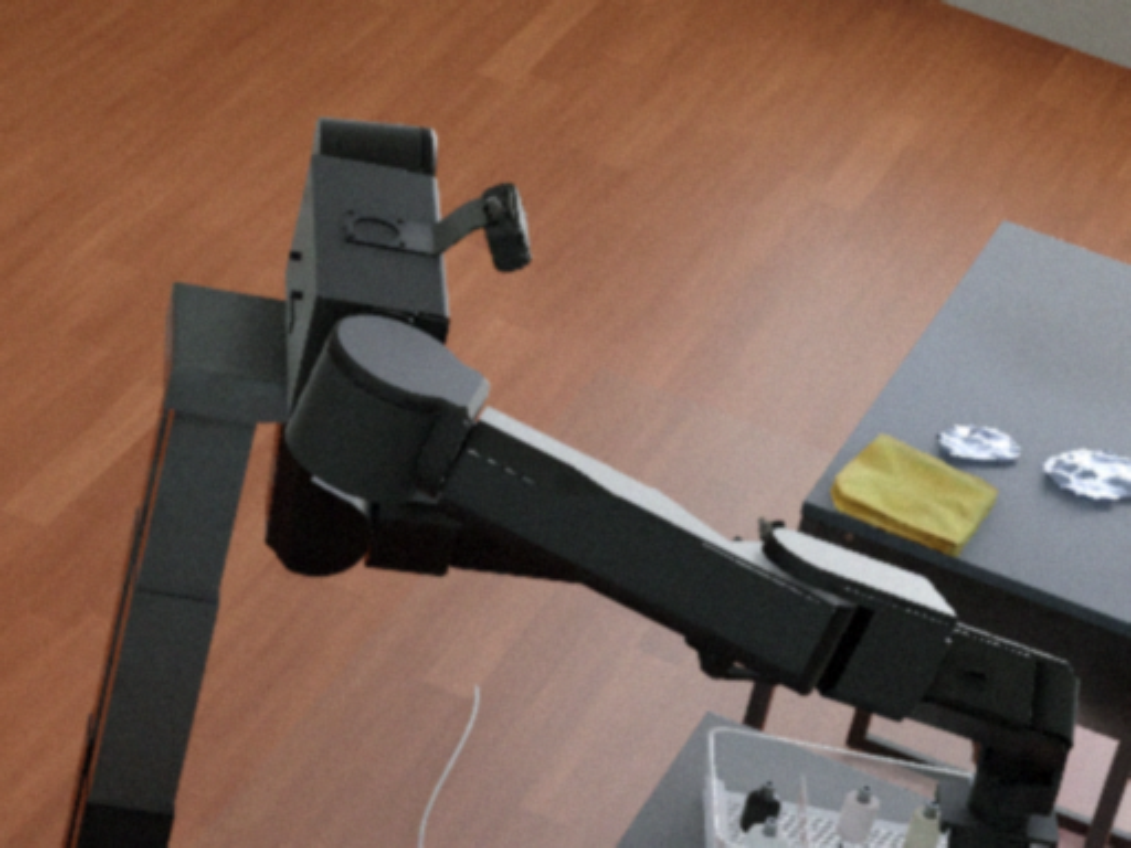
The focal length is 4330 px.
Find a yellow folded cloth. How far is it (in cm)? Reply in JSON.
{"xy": [935, 497], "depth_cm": 435.1}
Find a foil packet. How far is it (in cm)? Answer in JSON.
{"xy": [975, 447], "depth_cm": 447.2}
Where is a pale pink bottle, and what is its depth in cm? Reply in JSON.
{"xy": [851, 824], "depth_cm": 377.6}
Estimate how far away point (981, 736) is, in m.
3.558
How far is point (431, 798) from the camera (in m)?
4.984
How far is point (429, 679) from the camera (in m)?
5.245
